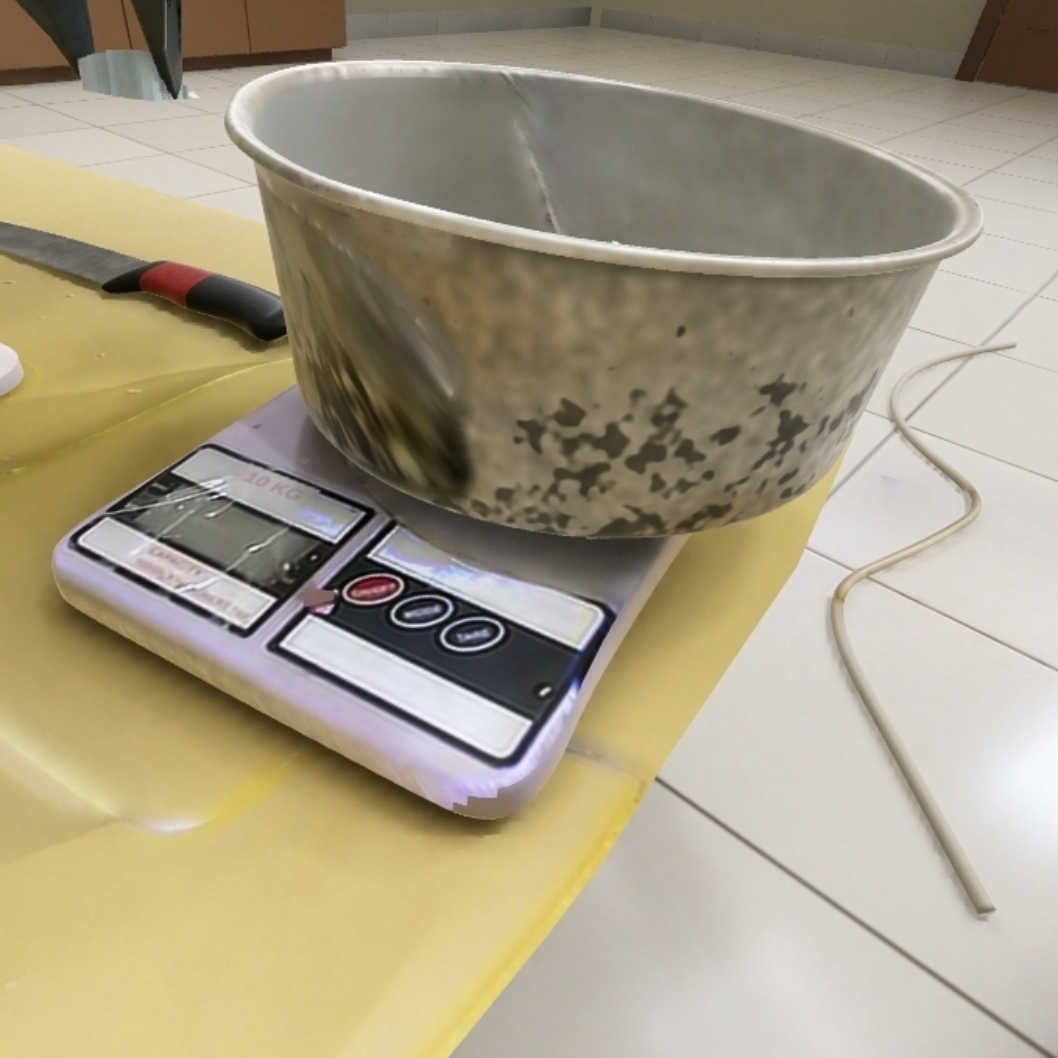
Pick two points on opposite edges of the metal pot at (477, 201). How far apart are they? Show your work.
Physical size ≈ 15.0 cm
Edge pixels: (272, 259), (892, 354)
Size in pixels = √((892 − 272)² + (354 − 259)²) = 627 px
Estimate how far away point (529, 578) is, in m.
0.204
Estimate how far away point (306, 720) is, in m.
0.180
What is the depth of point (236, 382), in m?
0.328
